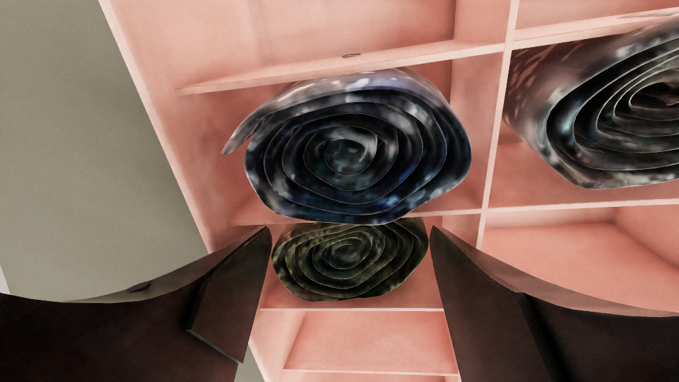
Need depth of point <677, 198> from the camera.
approx. 0.102 meters
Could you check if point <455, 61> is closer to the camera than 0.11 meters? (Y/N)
N
